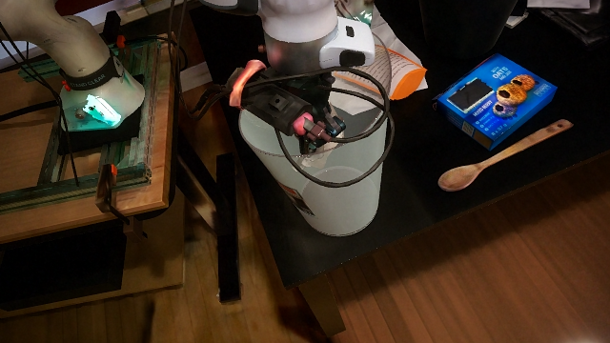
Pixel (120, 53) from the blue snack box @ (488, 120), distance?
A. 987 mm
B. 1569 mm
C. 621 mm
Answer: A
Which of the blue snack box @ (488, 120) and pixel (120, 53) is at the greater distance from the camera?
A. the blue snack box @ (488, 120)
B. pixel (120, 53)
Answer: B
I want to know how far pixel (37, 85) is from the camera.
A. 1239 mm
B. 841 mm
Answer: A
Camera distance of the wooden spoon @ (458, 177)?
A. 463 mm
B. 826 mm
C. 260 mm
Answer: B
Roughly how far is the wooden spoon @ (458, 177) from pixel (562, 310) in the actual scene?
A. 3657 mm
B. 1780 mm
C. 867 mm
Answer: C
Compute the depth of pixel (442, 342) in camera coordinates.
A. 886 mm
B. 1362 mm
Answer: B
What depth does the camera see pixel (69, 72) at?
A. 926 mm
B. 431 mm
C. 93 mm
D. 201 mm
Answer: A
